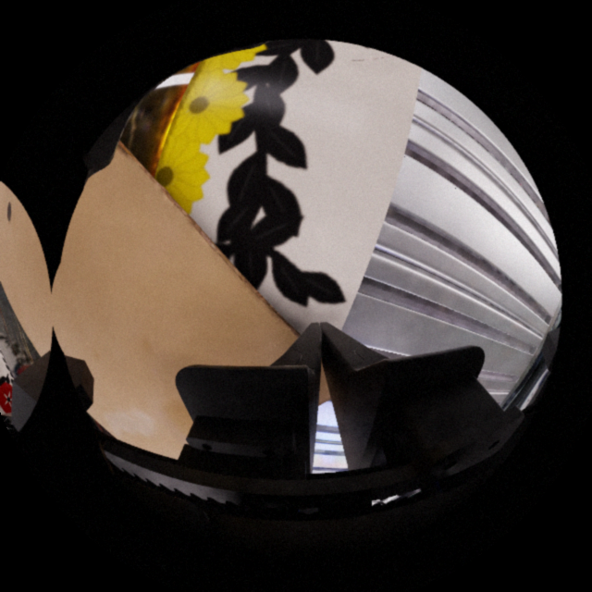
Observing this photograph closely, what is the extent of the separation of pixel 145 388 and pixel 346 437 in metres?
0.150

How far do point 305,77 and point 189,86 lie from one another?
0.064 meters

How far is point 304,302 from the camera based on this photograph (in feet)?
0.375

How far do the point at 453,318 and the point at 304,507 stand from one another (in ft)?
0.509

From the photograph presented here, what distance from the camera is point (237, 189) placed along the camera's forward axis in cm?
9.4

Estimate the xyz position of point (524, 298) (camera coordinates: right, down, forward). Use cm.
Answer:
(21.3, 0.2, 12.5)

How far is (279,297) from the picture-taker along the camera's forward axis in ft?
0.372

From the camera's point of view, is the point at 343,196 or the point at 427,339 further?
the point at 427,339

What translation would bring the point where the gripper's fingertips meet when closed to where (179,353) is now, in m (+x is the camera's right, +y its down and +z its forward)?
(-0.082, 0.016, 0.004)

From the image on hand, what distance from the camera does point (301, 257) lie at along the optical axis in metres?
0.106

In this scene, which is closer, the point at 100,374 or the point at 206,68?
the point at 206,68

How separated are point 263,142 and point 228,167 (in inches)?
0.80

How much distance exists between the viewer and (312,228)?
101mm

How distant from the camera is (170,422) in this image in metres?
0.143

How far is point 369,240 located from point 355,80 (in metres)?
0.090

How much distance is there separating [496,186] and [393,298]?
10.9 cm

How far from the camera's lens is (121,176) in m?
0.080

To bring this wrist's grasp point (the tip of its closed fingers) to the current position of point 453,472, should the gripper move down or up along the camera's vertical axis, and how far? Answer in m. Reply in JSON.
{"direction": "down", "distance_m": 0.016}

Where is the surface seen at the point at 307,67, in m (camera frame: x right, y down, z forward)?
(0.006, -0.118, 0.069)

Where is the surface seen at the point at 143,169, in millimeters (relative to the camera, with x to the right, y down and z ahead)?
(-82, -68, 84)

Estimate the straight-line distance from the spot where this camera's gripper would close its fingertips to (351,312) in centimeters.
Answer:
2.1

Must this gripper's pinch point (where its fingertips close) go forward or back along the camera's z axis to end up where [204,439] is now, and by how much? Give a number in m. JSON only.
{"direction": "back", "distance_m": 0.076}

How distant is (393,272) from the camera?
10.9cm

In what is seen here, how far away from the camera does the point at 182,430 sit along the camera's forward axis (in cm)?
14.6

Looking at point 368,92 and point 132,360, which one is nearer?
point 368,92
